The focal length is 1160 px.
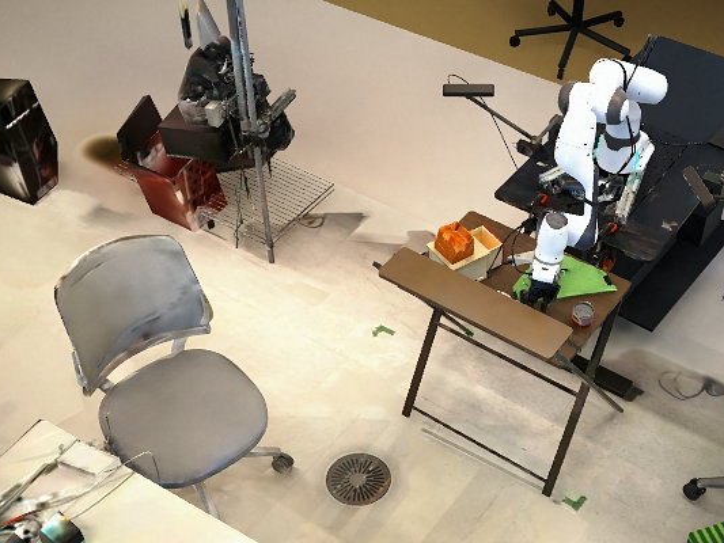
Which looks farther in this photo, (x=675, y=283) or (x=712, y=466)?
(x=675, y=283)

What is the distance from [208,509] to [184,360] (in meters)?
0.503

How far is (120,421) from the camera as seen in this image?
3687 mm

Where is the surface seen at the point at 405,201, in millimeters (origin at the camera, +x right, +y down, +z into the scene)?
(195, -313, 5175)

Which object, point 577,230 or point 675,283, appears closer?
point 577,230

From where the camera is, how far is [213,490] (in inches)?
160.21

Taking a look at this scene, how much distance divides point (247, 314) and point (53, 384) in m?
0.804

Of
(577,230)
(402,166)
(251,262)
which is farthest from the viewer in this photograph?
(402,166)

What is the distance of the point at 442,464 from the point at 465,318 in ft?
2.731

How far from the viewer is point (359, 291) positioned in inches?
187.79

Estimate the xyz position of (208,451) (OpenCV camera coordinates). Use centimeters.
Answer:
(-47.8, 56.1, 360.7)

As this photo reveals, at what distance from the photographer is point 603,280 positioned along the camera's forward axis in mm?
3751

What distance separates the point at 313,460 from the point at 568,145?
1.499m

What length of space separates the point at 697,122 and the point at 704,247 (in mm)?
635

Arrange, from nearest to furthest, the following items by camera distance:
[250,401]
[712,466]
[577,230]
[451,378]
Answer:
[577,230] < [250,401] < [712,466] < [451,378]

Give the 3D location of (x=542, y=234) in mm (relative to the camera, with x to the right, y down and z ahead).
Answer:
(539, -111, 3438)

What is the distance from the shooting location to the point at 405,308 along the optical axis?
184.49 inches

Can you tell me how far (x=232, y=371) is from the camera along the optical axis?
12.547 feet

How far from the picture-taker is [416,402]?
432.7 centimetres

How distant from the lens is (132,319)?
3738mm

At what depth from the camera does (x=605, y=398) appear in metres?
3.942

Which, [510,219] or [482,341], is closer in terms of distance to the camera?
[482,341]

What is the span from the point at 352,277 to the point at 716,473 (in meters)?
1.655
